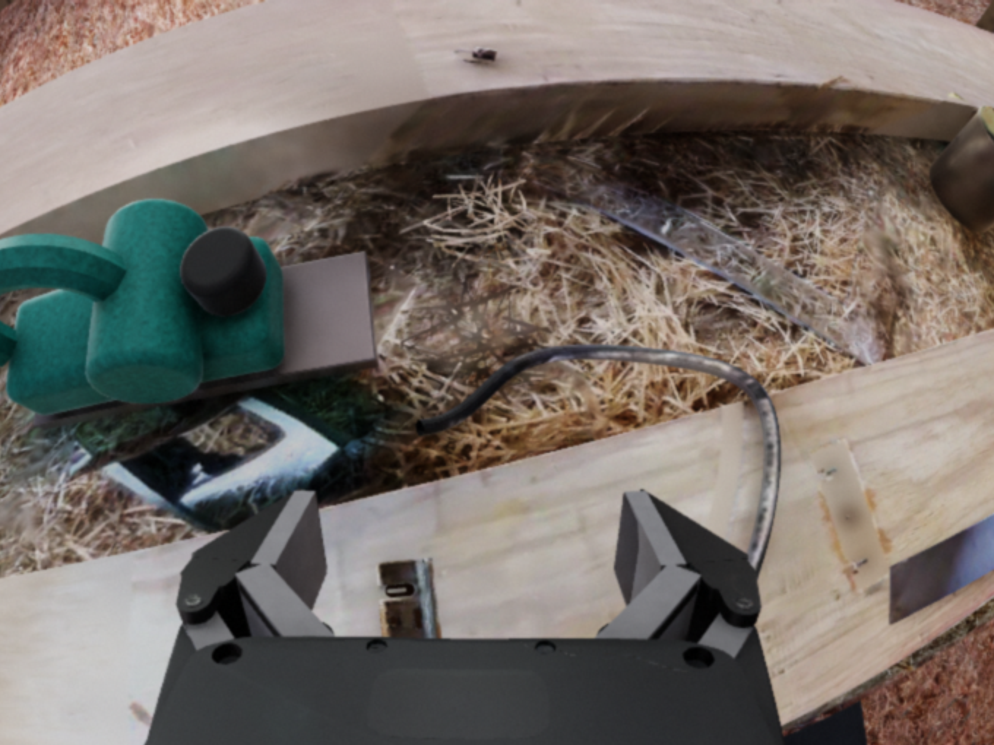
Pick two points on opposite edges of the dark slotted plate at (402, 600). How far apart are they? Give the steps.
Actual size: about 2.6 cm
Endpoints: (380, 602), (436, 597)
Apparent size = sqrt((436 - 380)^2 + (602 - 597)^2) = 56 px
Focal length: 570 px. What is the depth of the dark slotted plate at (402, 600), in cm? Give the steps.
Depth = focal length * actual size / apparent size = 570 * 2.6 / 56 = 26.5 cm
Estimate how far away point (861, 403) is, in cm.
28.4
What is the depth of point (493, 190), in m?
0.391
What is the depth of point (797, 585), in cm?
25.5
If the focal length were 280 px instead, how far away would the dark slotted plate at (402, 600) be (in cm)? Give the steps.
Depth = focal length * actual size / apparent size = 280 * 2.6 / 56 = 13.0 cm
